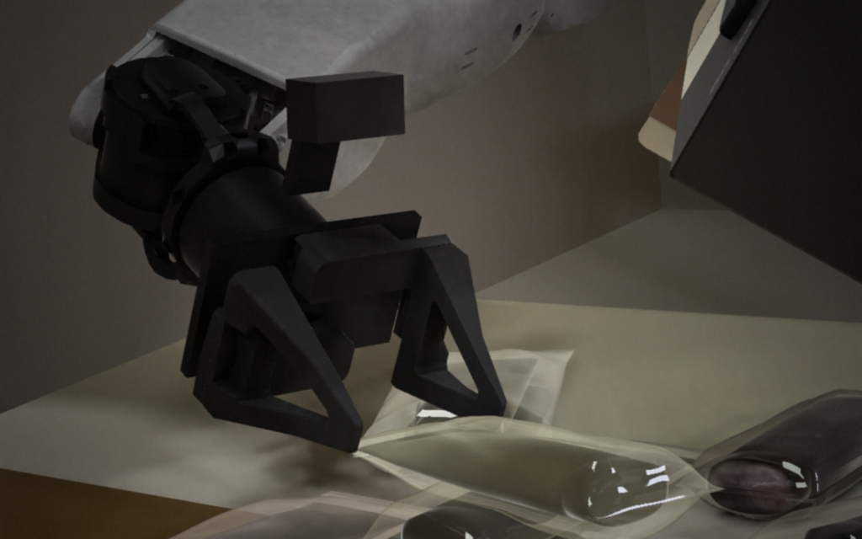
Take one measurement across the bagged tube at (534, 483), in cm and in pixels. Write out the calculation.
Real size ≈ 3.9 cm
Edges: (527, 525), (546, 424)
Apparent size = √((546 - 527)² + (525 - 424)²) = 103 px
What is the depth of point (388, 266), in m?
0.908
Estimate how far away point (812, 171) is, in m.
0.431
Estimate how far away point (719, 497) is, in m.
0.835
